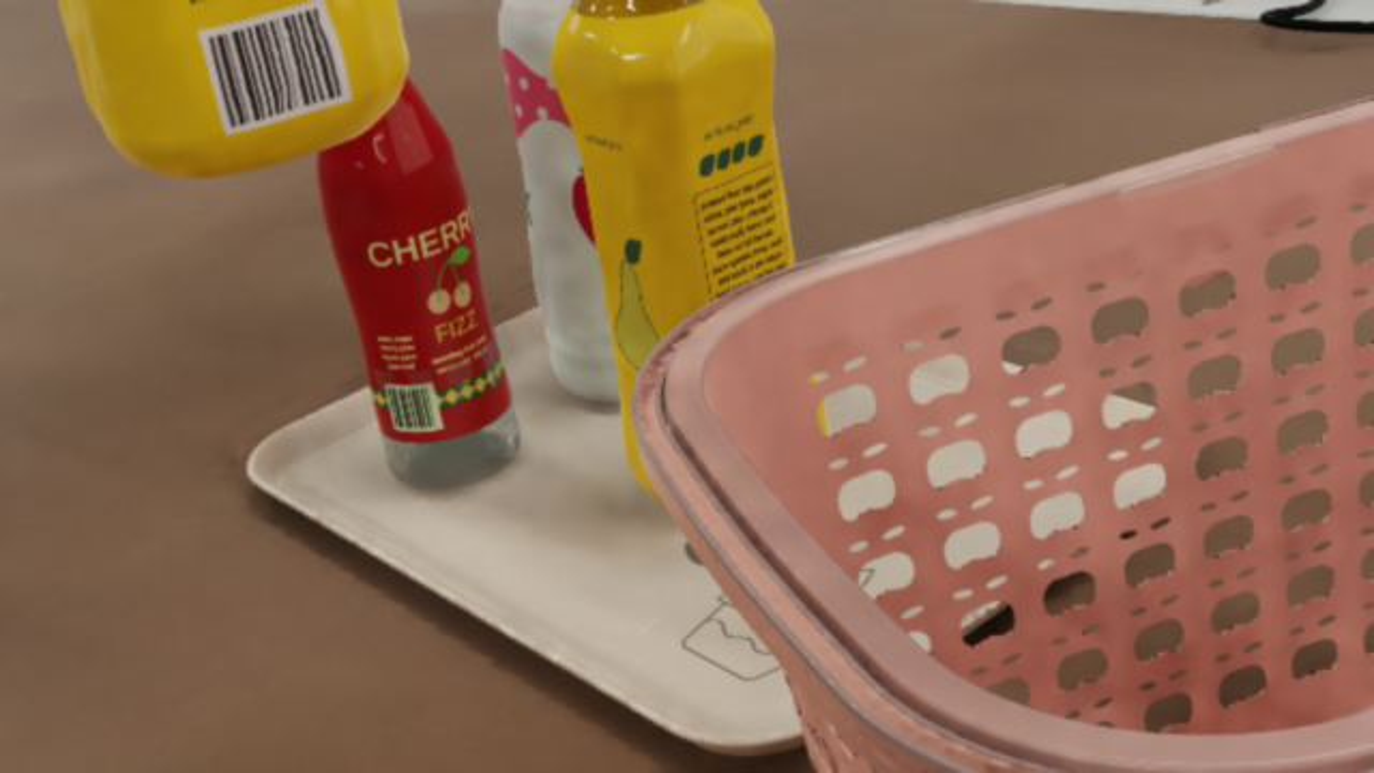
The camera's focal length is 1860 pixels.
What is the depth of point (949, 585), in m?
0.423
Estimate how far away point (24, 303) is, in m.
0.936
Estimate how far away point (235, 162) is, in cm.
36.9
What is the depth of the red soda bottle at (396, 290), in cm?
65.2
